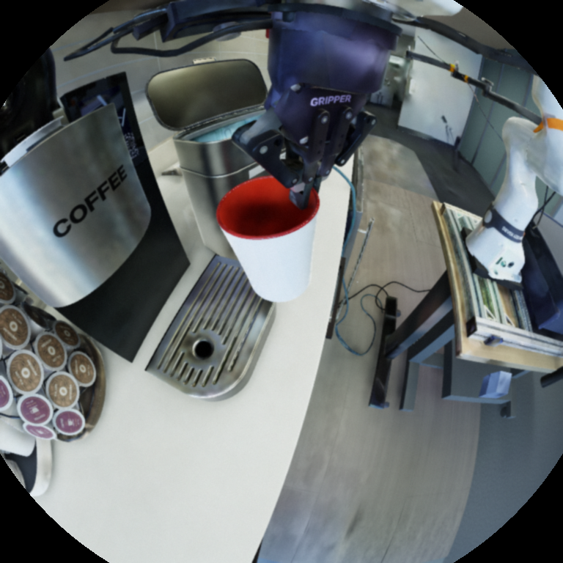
### What is the true 3D distance from the coffee pod at [58, 356] to the white red mug at [289, 243] (mm)?
around 302 mm

### What is the true 3D distance from the surface at [376, 438] to the drip tray at [193, 347] (mm)?
around 1085 mm

### What is the true 3D distance from the surface at [410, 241] to the surface at [407, 238] (mm)?
around 38 mm

### What is the true 3D distance from the surface at [177, 447] to the surface at [303, 462] (mm)?
around 905 mm

### What is the true 3D distance from the surface at [380, 300] to the surface at [185, 479] (mm)?
around 1377 mm

### Estimate the depth separation of the surface at [303, 462] relative to the drip tray at [193, 347]. Use mm.
around 563 mm

